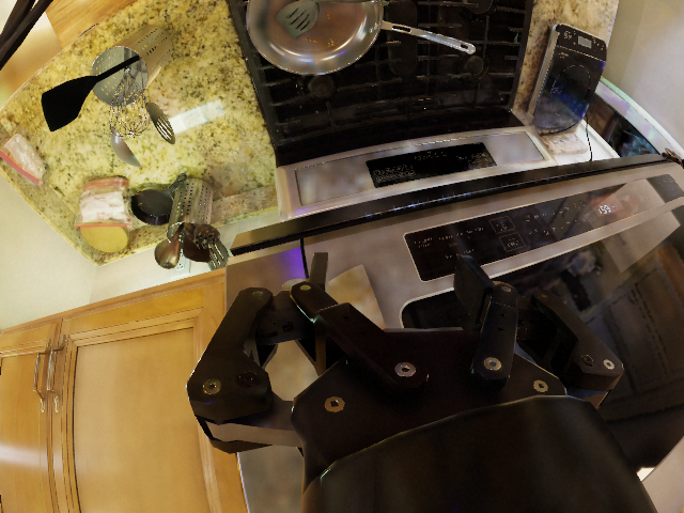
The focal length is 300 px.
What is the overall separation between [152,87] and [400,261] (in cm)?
70.2

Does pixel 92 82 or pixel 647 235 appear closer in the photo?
pixel 647 235

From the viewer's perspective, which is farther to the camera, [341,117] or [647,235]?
[341,117]

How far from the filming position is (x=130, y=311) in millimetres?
327

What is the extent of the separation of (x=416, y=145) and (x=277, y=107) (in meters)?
0.364

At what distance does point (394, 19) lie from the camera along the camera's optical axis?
52.6 cm

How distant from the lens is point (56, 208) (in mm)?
627

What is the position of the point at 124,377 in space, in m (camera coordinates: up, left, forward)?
(-0.157, 0.282, 0.289)

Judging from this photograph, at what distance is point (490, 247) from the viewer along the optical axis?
23.3cm

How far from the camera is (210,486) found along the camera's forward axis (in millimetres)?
214

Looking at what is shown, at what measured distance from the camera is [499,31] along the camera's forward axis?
56.6cm

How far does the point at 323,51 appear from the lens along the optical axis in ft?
1.793

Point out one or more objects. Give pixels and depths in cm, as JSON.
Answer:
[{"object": "utensil holder", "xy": [202, 203], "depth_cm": 74.4}, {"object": "steel ladle", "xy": [125, 151], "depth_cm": 41.1}, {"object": "grey utensil", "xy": [304, 4], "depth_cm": 40.5}, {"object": "stovetop", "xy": [254, 64], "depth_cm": 54.6}, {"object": "portable induction cooktop", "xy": [568, 70], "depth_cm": 58.0}, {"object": "metal spoon", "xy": [156, 115], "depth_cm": 42.1}]

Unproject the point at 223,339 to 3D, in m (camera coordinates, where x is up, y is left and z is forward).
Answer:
(-0.026, 0.037, 0.085)

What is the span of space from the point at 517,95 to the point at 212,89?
890 millimetres

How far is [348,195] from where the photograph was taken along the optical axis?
0.628 metres

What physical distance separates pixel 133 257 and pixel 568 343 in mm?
1082

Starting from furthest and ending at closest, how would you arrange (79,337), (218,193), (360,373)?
1. (218,193)
2. (79,337)
3. (360,373)
